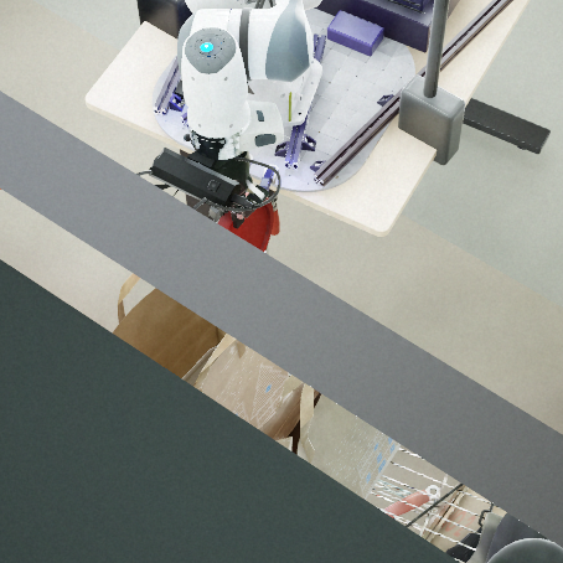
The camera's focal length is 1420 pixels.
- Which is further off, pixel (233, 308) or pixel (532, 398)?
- pixel (532, 398)
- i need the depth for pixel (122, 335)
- approximately 2.3 meters
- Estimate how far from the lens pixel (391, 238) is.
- approximately 3.9 meters
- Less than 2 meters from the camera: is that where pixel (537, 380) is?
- no
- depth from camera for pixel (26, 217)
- approximately 4.0 meters
